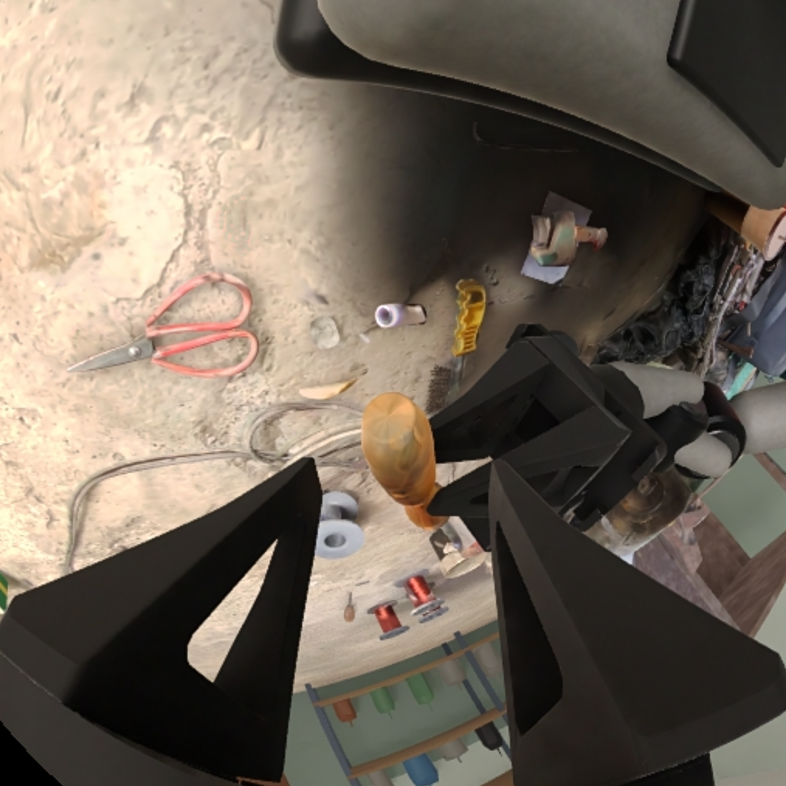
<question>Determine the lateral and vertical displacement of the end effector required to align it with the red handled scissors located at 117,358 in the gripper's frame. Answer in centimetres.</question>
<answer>left: 27.5 and down: 4.6</answer>
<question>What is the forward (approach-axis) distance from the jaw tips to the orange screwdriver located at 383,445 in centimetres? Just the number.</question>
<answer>0.6</answer>
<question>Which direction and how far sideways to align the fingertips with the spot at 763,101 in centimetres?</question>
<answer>right: 21.1</answer>
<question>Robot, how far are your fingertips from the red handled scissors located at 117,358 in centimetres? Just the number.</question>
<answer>32.3</answer>
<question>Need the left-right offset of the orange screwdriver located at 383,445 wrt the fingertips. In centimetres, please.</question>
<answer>left: 0.5</answer>
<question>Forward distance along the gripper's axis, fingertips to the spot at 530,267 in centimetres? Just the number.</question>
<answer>35.6</answer>
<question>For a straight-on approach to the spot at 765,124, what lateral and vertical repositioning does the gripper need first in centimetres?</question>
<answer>right: 22.2 and up: 13.6</answer>
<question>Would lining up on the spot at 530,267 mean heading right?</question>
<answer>Yes.</answer>
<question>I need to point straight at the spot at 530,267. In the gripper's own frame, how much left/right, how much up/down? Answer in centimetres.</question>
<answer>right: 11.0 and down: 2.4</answer>
